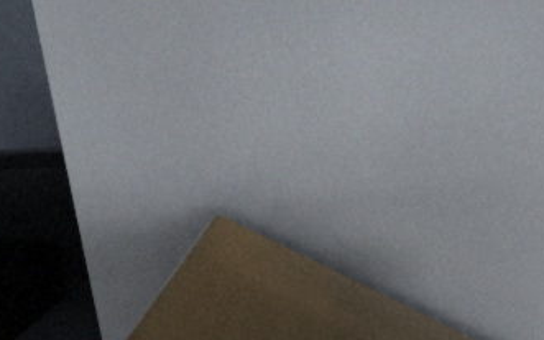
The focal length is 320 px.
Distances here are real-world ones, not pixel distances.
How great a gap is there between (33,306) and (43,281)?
5.1 centimetres

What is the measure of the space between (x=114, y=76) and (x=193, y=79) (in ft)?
0.128

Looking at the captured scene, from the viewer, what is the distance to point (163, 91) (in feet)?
0.536

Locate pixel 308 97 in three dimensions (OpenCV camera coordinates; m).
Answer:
(0.019, -0.038, 0.160)

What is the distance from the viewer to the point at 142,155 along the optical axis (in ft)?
0.561

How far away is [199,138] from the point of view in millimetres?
168

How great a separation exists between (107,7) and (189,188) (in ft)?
0.314

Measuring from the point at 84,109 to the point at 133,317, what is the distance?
11.7 centimetres

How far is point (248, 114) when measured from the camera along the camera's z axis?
164 mm

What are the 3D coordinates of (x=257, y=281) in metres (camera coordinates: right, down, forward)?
(-0.005, 0.038, 0.117)

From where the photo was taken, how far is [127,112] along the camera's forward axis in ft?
0.547

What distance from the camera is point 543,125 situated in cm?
15.7

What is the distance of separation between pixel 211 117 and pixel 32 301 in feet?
2.655

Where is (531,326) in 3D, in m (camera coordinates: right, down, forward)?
(0.148, 0.087, 0.180)

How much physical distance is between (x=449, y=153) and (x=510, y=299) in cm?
9.2

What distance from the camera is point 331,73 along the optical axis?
15.7 cm

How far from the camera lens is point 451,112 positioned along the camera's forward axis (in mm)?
158

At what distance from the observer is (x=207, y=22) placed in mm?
155
